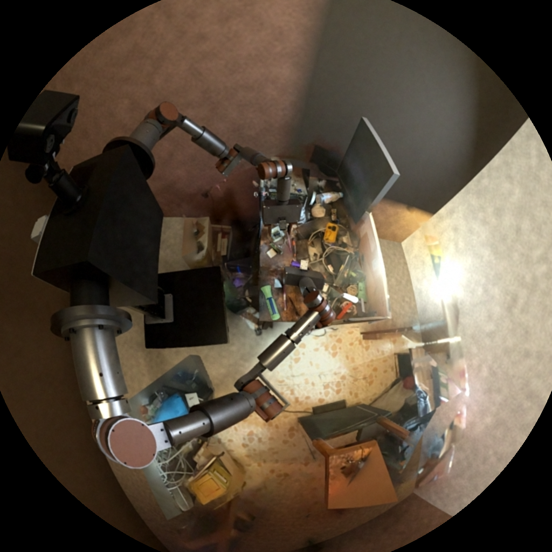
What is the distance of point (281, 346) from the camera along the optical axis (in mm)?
530

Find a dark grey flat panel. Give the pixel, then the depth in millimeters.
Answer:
(362,187), 892 millimeters

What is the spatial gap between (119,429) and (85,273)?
252mm

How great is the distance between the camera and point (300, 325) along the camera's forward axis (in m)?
0.56

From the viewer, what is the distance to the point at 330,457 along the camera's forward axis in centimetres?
62.7

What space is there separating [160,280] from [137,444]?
112.5 centimetres

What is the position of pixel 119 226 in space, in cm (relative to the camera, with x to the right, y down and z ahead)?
(-29.8, -9.5, 30.7)

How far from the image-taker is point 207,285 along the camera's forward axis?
3.878ft

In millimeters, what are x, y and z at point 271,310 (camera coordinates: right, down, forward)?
(-17, 142, 849)

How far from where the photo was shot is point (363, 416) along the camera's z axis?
1028 millimetres

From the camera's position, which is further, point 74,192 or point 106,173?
point 106,173

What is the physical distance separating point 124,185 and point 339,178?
1193mm

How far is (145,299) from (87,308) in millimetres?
206

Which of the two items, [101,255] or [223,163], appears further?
[223,163]

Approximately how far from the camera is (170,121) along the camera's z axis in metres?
0.46

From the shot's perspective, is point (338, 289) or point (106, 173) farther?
point (338, 289)

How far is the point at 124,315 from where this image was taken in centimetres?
28.5

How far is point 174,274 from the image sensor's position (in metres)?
1.18
